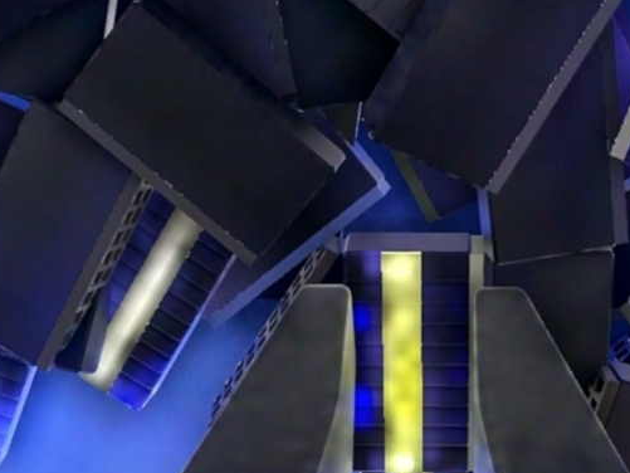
From where the picture was taken, the point at (468, 209) is about 135 millimeters away.
The distance from the camera to the point at (582, 52) is 107 millimeters.
Measured from the camera, the point at (279, 263) is 132 millimeters away.
From the point at (551, 179) to the point at (279, 263) it is 29 millimeters.
distance from the point at (582, 52) to the point at (171, 201) is roughly 38 millimeters
Of the point at (247, 417) and the point at (71, 264), the one in front from the camera's view is the point at (247, 417).
As the crow flies, the point at (71, 264) to the point at (468, 209) is 38 millimeters.
